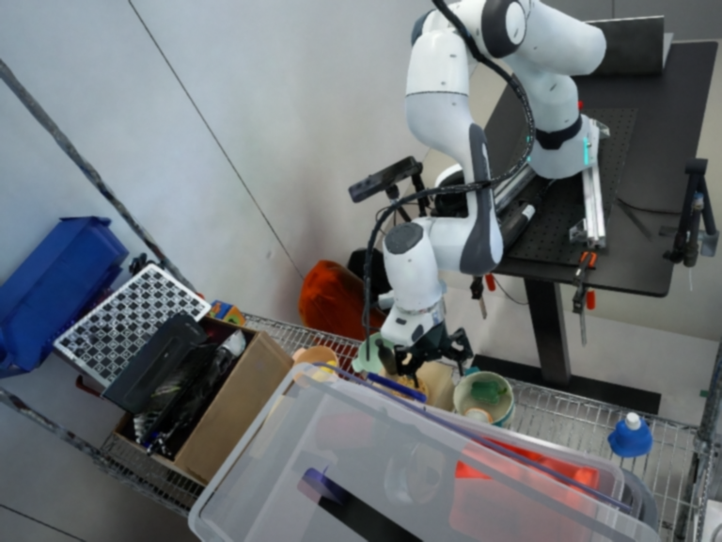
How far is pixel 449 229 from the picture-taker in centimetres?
98.1

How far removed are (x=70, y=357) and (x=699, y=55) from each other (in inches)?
75.55

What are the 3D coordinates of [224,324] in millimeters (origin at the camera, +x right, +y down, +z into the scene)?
(-334, 130, 1385)

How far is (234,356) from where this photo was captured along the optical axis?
4.240 ft

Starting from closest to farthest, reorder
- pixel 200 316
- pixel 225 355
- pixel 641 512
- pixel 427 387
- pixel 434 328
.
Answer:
pixel 641 512 → pixel 434 328 → pixel 427 387 → pixel 225 355 → pixel 200 316

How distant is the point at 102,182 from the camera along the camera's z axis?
53.74 inches

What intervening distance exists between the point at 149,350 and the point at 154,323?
0.14 m

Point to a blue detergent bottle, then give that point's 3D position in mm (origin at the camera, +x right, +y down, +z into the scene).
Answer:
[640, 445], at (510, 318, 1033)

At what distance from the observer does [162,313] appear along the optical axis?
1.36 m

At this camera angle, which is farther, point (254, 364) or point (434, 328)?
point (254, 364)

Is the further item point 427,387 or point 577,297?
point 577,297

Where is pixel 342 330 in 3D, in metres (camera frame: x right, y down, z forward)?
(-0.068, 0.221, 2.094)

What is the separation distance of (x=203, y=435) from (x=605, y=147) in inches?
50.35

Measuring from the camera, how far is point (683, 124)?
1545 mm

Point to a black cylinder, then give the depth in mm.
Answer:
(510,224), 1442 mm

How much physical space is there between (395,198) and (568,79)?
1.617 feet

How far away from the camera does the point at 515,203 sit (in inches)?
60.73

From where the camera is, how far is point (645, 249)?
4.336ft

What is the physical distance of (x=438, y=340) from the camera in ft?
3.39
